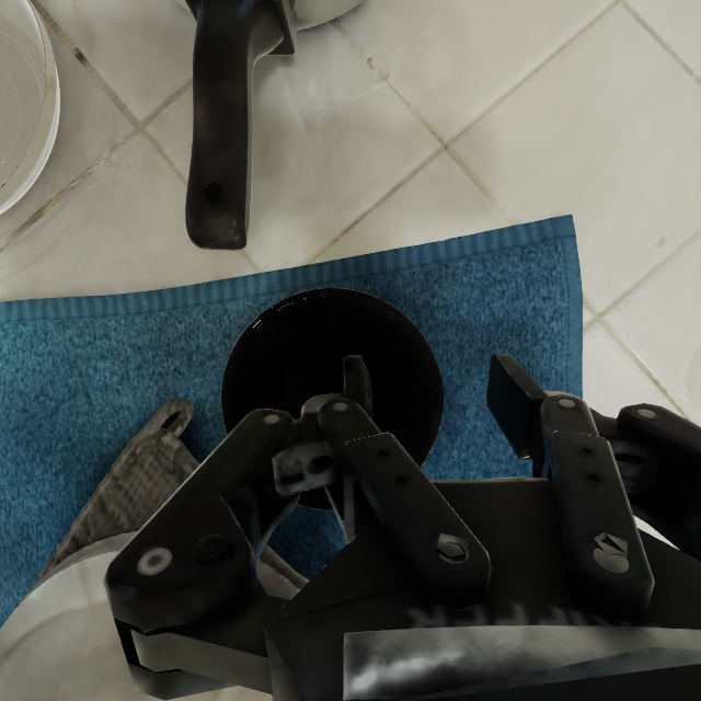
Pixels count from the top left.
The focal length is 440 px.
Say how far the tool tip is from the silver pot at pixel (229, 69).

approximately 5.4 in

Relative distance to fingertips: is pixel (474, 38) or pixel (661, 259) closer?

pixel (661, 259)

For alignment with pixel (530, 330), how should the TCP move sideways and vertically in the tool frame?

2.3 in to the right, then 0.1 in up

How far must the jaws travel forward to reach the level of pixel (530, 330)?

approximately 1.8 in

